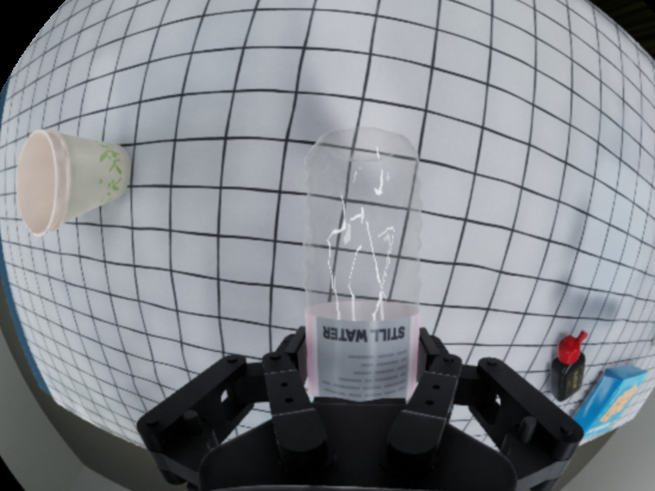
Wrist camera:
**Question:** Measured only along the gripper's pointing direction, how far away from the fingertips is the black bottle at (561, 373)? (in millimeters)
**Answer:** That'd be 82 mm.

**Question:** Project the fingertip-to-blue cookie package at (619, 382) vector onto the approach axis: how long is it? (in millimeters)
**Answer:** 89 mm from the fingertips.

**Question:** For the next grasp on the blue cookie package, shift left or shift right?
**Answer:** right

**Question:** With depth held fixed, what translation aligns the gripper with the black bottle at (561, 373)? (in millimeters)
**Answer:** Needs 232 mm to the right and 90 mm down to point at the black bottle at (561, 373).

**Question:** wrist camera vertical offset from the gripper's centerline to the blue cookie package
(in millimeters)
**Answer:** Target offset 137 mm down.

